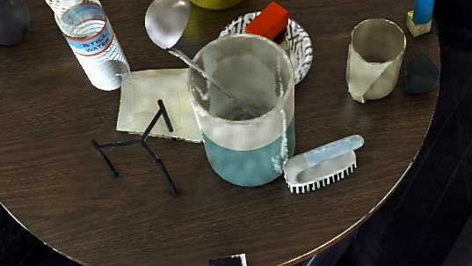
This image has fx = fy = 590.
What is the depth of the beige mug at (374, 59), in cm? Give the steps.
Physical span ≈ 12.2 cm
Edge pixels: (370, 99), (380, 18)
Span in pixels = √((380 − 370)² + (99 − 18)²) = 82 px
Distance from the camera = focal length × physical span / span in pixels = 590 × 12.2 / 82 = 87.8 cm
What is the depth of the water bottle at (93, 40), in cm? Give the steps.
Physical span ≈ 6.2 cm
Edge pixels: (73, 51), (113, 31)
Span in pixels = √((113 − 73)² + (51 − 31)²) = 45 px
Distance from the camera = focal length × physical span / span in pixels = 590 × 6.2 / 45 = 81.3 cm
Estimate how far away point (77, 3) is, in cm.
77.5
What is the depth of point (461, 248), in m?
1.552
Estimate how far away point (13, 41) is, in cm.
96.4
